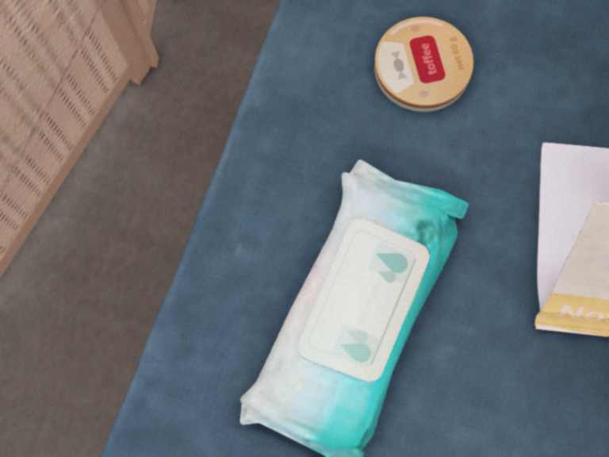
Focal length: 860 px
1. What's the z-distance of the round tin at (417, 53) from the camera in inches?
about 27.2 in
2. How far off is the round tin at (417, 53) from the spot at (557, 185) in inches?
about 6.0 in
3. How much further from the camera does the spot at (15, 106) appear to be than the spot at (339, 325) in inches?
about 22.8 in
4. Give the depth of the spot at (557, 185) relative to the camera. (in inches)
about 26.3 in
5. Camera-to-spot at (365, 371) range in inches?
about 22.9 in
